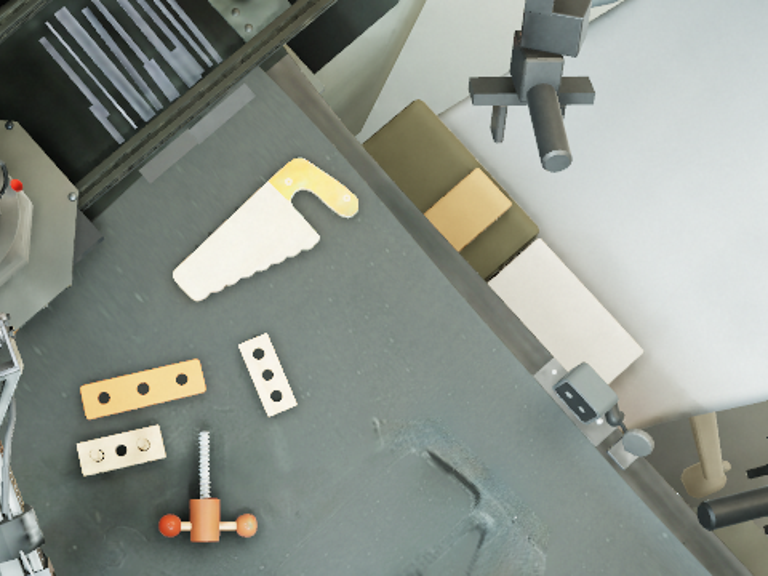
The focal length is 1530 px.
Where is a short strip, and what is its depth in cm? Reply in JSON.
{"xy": [264, 364], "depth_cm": 137.0}
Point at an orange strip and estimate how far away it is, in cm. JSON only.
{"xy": [128, 396], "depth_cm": 136.6}
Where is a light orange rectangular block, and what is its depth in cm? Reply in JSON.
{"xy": [455, 215], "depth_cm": 158.6}
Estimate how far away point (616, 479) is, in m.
1.361
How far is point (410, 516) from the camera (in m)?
1.356
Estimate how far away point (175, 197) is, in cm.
140.1
